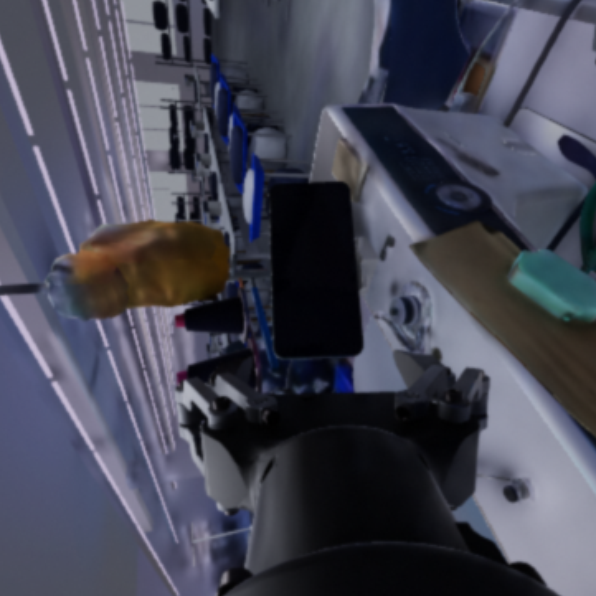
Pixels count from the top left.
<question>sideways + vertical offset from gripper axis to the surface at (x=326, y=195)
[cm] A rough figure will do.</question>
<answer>1 centimetre to the right / 11 centimetres up</answer>
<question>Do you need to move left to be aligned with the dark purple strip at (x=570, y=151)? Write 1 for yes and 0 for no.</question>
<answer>0</answer>
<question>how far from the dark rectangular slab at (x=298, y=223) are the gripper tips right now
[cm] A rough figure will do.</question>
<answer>14 centimetres</answer>
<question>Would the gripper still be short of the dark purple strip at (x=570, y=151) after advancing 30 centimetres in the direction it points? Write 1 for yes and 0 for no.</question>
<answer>0</answer>
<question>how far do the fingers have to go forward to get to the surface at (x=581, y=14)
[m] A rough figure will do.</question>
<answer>0.17 metres</answer>
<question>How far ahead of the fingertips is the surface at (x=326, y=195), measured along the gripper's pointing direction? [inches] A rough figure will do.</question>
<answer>5 inches</answer>
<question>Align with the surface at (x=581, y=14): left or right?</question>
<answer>Right</answer>
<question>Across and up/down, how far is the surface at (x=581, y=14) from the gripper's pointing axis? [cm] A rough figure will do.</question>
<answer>25 centimetres to the right / 29 centimetres up</answer>
